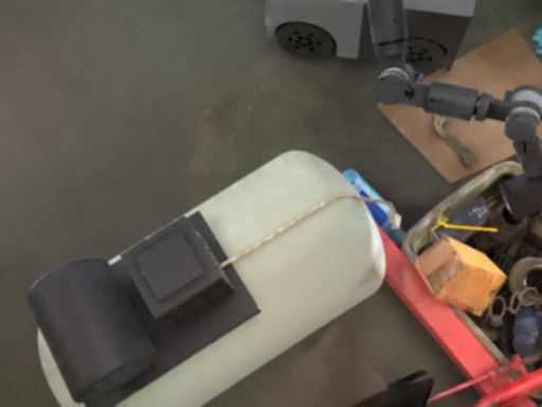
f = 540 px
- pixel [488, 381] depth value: 4 feet
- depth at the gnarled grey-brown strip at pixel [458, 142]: 5 feet
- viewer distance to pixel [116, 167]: 6 feet
